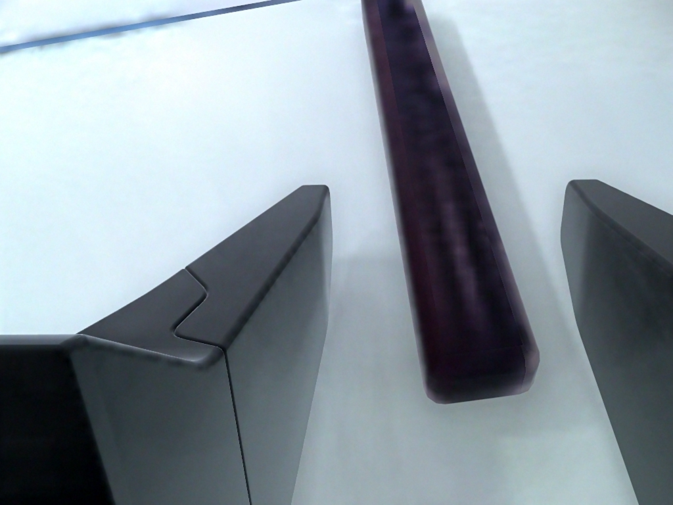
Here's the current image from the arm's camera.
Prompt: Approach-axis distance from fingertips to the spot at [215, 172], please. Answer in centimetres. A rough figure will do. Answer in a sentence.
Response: The remaining forward travel before the fingers are even with the spot at [215, 172] is 2cm.

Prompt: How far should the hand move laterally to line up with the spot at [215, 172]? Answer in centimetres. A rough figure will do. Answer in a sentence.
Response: Taken left-right from the claw, the spot at [215, 172] is located 4cm left.

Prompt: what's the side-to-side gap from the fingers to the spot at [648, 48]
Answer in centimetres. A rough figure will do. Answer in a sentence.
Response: Relative to the jaws, the side-to-side position of the spot at [648, 48] is 4cm right.

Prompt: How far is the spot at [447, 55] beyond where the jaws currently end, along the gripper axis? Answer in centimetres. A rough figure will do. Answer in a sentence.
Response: The fingertips would draw level with the spot at [447, 55] after a forward move of 5cm.

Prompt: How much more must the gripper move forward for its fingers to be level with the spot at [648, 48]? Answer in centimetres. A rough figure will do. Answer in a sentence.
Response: Moving straight along its axis, the tool tip reaches the level of the spot at [648, 48] after 4cm.

